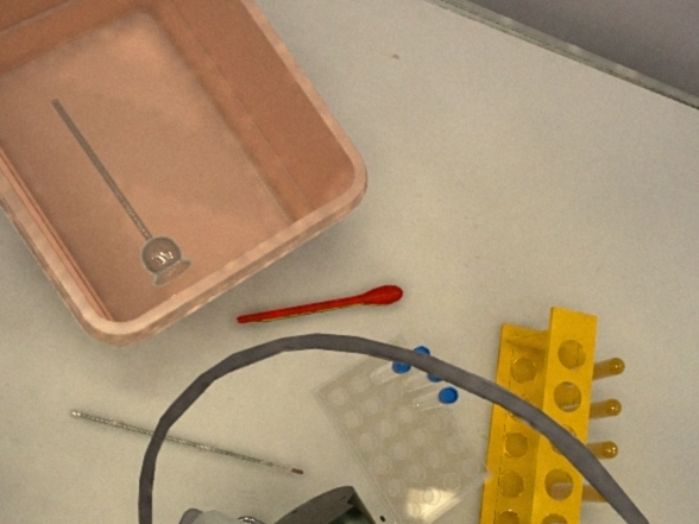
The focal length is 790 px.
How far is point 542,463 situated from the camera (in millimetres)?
562

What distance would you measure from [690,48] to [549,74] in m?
0.140

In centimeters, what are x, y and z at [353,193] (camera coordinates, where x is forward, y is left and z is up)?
(52.7, -0.3, 4.6)

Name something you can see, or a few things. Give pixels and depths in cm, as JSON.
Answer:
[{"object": "glass thermometer", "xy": [207, 448], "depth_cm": 59.7}, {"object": "clear glassware", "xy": [161, 250], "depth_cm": 60.1}, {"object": "red thin spatula", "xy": [384, 295], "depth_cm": 65.7}]

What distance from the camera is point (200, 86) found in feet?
2.218

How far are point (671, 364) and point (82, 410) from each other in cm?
50.8

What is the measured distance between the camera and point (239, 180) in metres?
0.663

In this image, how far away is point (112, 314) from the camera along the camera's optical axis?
1.997 feet

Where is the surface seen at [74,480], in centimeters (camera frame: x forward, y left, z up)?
(57.6, 20.3, -16.1)

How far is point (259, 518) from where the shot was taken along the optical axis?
597 mm

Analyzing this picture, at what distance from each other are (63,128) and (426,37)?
1.101 ft

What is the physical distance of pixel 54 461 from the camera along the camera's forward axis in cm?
57.7

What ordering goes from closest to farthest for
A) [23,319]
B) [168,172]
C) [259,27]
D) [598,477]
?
[598,477]
[259,27]
[23,319]
[168,172]

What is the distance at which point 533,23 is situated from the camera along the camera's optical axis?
80.1 cm

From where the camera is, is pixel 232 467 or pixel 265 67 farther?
pixel 232 467

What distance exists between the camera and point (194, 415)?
1.993 feet

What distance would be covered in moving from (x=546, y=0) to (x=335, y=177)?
34.1 cm
